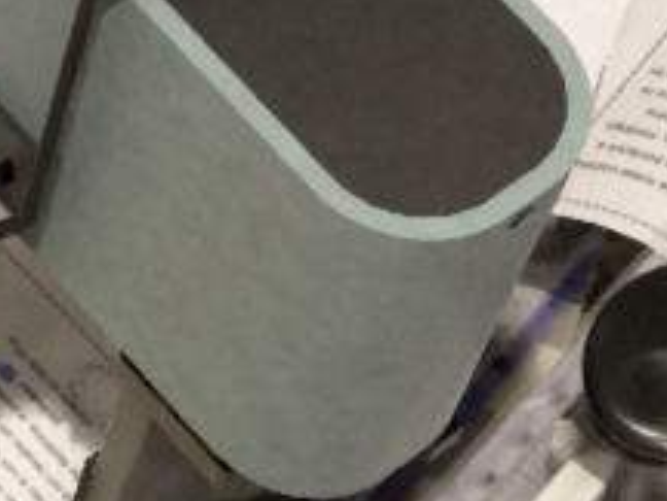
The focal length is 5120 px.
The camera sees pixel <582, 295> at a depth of 93.7 centimetres.
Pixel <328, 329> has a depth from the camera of 74.5 centimetres.
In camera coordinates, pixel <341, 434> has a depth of 77.1 centimetres.
